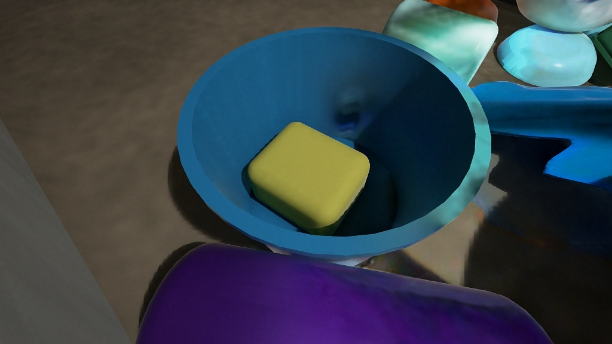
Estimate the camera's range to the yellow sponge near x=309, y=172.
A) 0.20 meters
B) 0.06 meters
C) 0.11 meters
A
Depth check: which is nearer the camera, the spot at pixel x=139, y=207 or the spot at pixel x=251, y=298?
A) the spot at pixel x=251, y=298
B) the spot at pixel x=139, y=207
A
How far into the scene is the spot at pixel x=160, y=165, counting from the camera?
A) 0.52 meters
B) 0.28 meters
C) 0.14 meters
B
